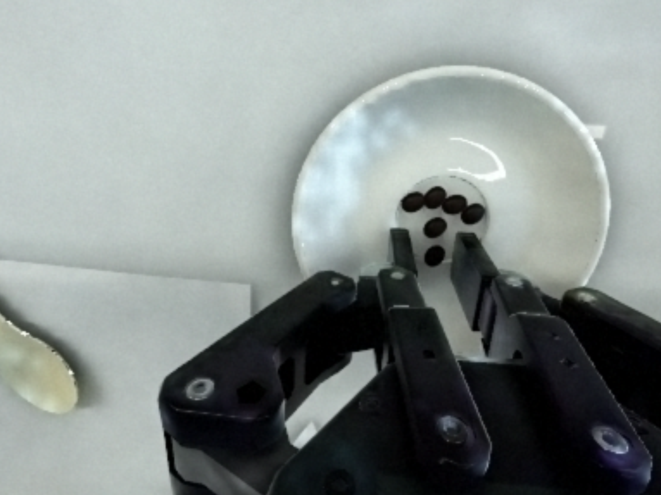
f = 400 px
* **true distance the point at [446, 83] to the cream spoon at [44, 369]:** 236 mm
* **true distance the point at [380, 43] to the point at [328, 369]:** 114 mm
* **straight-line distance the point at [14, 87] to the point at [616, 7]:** 232 mm
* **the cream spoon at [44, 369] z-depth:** 222 mm
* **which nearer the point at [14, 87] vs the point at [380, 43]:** The point at [380, 43]
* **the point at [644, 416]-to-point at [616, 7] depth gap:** 27 mm
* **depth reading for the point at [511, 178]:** 153 mm
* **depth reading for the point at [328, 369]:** 119 mm
